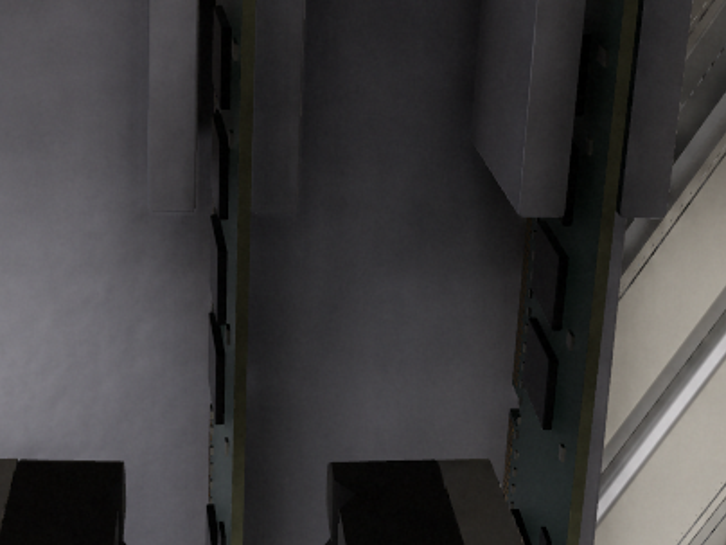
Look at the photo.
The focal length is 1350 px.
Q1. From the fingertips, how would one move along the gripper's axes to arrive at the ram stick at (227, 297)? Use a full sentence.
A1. Relative to the gripper's fingertips, the ram stick at (227, 297) is positioned 0.0 inches right, 0.5 inches up and 0.8 inches forward.

